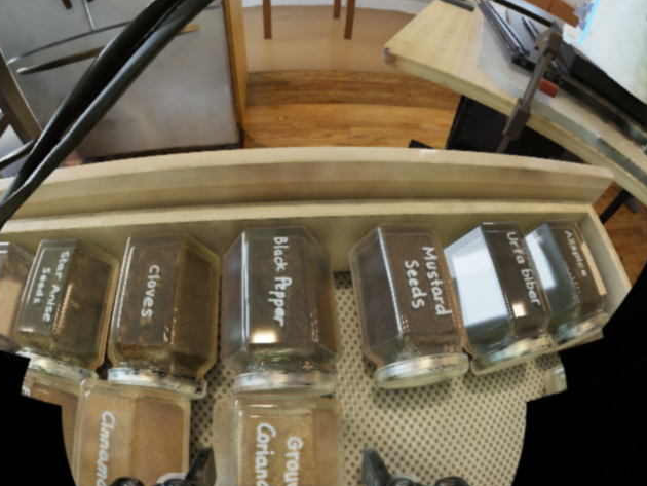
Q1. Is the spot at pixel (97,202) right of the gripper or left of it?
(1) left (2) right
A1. 1

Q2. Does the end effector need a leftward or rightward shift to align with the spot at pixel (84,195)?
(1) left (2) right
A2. 1

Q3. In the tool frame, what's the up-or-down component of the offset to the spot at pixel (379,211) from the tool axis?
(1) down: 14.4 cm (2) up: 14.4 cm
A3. 2

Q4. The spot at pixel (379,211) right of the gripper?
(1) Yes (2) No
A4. 1

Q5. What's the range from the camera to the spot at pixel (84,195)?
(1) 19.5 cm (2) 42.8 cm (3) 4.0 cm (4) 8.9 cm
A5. 1

